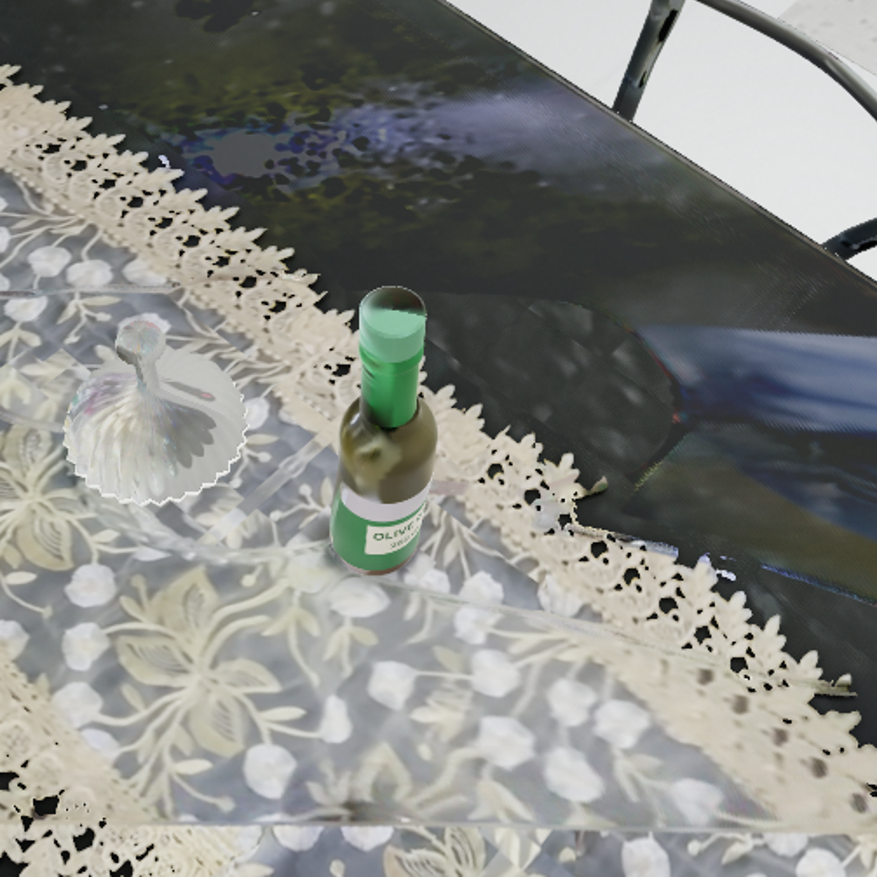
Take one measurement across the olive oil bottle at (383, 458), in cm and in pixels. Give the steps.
Physical size ≈ 5.1 cm
Edges: (338, 454), (433, 464)
Apparent size = √((433 − 338)² + (464 − 454)²) = 96 px
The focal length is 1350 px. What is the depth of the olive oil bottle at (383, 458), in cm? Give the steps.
Depth = focal length × physical size ÷ apparent size = 1350 × 5.1 ÷ 96 = 71.7 cm
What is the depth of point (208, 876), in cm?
68.7
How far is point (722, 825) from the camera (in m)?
0.736
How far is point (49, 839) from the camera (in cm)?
68.8
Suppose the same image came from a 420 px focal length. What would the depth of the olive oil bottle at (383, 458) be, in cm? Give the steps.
Depth = focal length × physical size ÷ apparent size = 420 × 5.1 ÷ 96 = 22.3 cm
